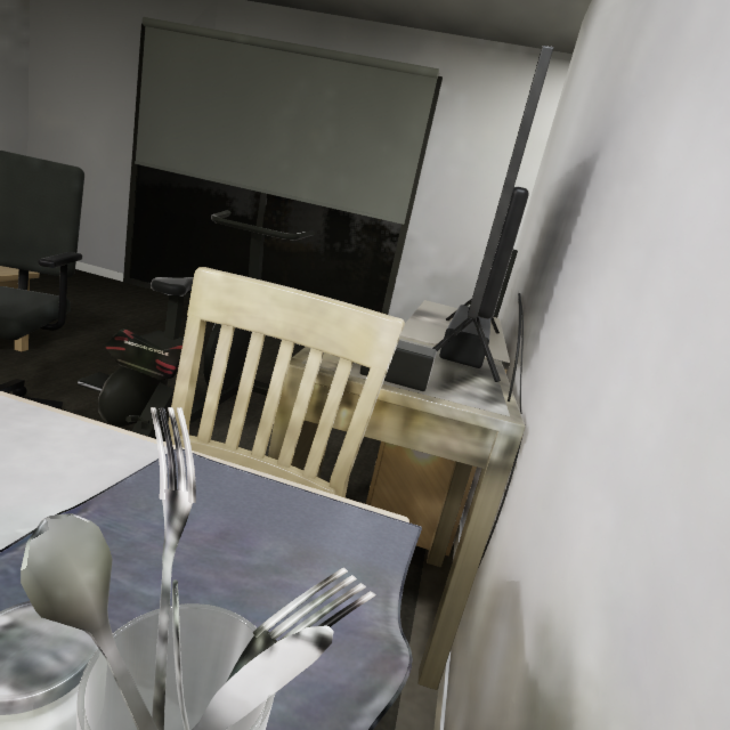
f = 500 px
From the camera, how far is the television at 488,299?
It's about 45.7 inches away.

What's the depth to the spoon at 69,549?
I'd estimate 7.9 inches.

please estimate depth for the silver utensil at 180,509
The silver utensil at 180,509 sits about 9.3 inches away.

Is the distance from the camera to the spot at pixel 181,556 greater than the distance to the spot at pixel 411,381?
no

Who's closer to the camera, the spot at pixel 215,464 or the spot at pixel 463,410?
The spot at pixel 215,464 is closer to the camera.

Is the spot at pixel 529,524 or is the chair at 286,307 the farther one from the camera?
The chair at 286,307 is the farther one.

